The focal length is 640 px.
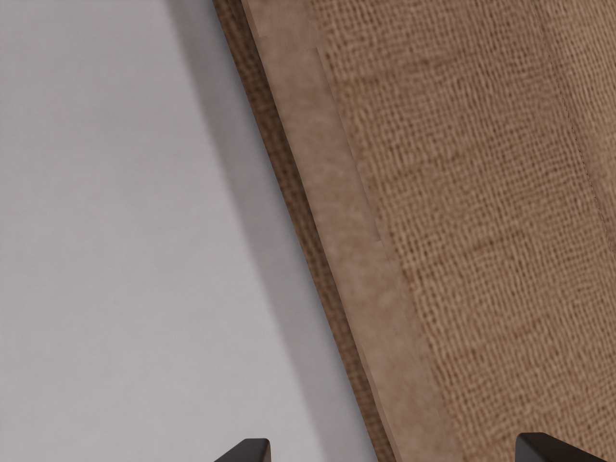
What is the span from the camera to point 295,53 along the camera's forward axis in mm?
175

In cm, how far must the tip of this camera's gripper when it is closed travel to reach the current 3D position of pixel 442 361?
8.7

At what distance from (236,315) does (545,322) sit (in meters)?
0.097

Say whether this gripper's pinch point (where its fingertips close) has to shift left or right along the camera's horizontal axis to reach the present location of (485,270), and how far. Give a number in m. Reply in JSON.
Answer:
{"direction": "right", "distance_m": 0.040}

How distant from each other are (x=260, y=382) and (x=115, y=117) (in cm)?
8.6

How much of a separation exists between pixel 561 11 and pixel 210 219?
15.0 centimetres

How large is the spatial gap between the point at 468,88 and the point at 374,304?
73 millimetres

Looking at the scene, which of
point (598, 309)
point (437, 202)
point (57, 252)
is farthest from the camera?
point (598, 309)

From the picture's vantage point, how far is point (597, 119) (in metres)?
0.233

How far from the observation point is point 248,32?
0.602ft

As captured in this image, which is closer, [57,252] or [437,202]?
[57,252]

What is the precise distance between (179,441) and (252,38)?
0.378ft

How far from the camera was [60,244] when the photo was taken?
168mm

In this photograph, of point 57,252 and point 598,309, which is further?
point 598,309

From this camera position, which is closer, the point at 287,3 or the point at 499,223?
the point at 287,3

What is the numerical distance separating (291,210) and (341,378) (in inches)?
2.12

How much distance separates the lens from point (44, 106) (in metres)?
0.170

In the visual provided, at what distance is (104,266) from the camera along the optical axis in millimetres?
172

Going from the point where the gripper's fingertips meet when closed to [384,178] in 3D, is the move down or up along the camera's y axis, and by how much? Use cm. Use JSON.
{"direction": "up", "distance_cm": 5.3}

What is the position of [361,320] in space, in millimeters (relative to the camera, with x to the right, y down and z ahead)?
(15, 25, 177)

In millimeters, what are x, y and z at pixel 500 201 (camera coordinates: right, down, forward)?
(60, -9, 197)

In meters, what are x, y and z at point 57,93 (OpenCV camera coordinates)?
(-0.067, -0.037, 0.171)

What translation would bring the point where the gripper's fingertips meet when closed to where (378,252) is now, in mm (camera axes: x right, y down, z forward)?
(6, -32, 77)

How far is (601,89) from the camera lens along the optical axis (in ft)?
0.771

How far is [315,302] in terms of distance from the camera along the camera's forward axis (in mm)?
194

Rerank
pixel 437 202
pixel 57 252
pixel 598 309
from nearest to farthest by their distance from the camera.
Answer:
pixel 57 252
pixel 437 202
pixel 598 309

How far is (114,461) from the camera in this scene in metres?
0.168
